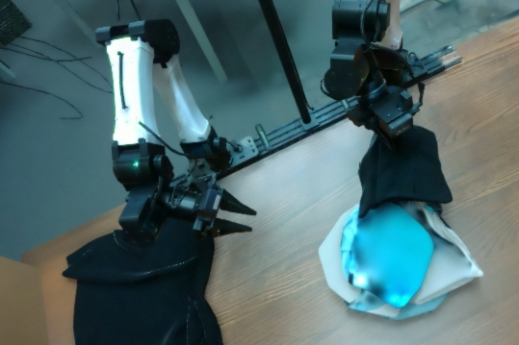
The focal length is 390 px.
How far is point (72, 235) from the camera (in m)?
1.06
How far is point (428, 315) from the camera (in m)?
0.81
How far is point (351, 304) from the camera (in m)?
0.78
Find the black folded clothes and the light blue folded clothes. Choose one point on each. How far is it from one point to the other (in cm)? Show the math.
Black folded clothes: at (418, 147), depth ≈ 76.9 cm
Light blue folded clothes: at (404, 246), depth ≈ 76.7 cm
Gap across the image ≈ 19.7 cm
Depth gap = 76.9 − 76.7 = 0.2 cm
Total distance = √(gap across the image² + depth gap²) = √(19.7² + 0.2²) = 19.7 cm
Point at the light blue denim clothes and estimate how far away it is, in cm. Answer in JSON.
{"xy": [403, 313], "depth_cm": 76.7}
